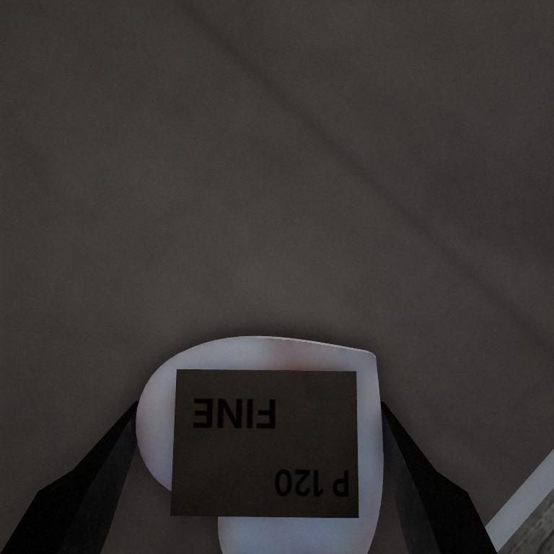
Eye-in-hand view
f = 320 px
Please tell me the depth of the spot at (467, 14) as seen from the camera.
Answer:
Roughly 0.152 metres from the viewpoint.
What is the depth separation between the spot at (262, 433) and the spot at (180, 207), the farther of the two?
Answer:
The spot at (180, 207) is farther by 0.041 metres.
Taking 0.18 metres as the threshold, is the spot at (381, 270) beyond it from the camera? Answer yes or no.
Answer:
No.
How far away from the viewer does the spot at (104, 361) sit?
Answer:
The camera is 0.135 metres from the spot at (104, 361).
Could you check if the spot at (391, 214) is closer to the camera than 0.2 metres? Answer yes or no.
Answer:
Yes.
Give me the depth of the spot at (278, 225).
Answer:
It's 0.141 metres away.
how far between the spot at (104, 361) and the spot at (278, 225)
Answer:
It comes to 0.094 metres.
